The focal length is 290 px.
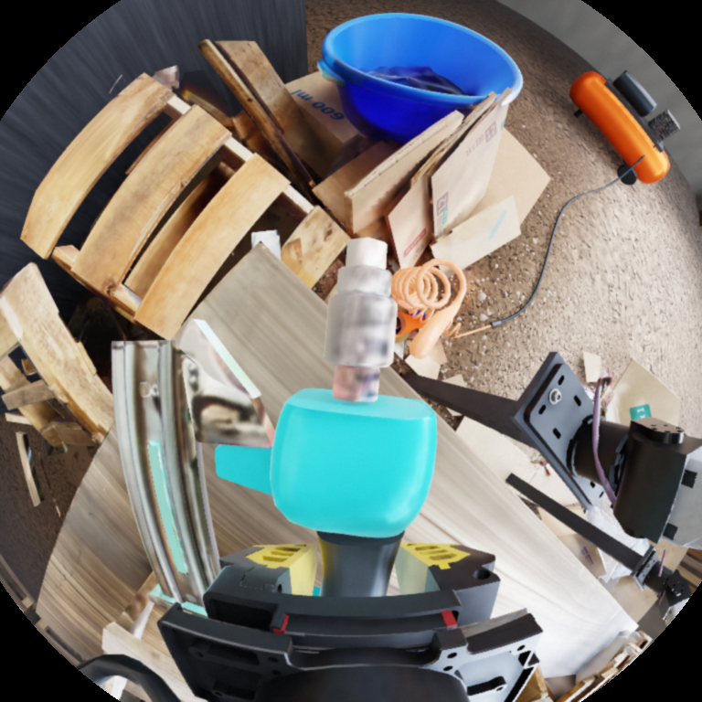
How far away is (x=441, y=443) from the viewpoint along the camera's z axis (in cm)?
22.5

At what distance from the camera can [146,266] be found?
45.3 centimetres

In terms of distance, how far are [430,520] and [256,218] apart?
0.522 metres

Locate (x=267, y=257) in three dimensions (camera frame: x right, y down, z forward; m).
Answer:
(-0.067, -0.075, 0.216)

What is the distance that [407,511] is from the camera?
94mm

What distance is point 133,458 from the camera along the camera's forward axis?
128 millimetres

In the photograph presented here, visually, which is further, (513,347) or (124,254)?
(513,347)

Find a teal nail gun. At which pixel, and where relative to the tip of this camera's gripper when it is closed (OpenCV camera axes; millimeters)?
(339, 473), offset (-7, -67, -35)

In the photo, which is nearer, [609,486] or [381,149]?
[609,486]

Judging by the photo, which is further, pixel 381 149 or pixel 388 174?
pixel 381 149

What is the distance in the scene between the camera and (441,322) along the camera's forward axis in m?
0.201

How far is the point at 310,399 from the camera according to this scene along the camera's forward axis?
11.4 centimetres

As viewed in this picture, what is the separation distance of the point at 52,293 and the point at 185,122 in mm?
1106

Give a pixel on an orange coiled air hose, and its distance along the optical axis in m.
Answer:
(442, 321), 0.203 m

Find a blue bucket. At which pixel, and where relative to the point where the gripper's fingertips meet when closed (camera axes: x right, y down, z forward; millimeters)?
[479,66], offset (386, -971, 375)

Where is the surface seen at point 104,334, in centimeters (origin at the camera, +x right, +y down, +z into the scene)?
(-109.5, -7.5, 95.8)

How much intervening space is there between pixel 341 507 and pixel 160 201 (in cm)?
52.8

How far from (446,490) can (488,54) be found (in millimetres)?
1086

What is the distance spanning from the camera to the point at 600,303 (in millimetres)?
1031

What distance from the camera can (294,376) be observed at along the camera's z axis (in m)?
0.217

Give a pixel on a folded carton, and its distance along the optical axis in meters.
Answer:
(402, 216), 0.592 meters
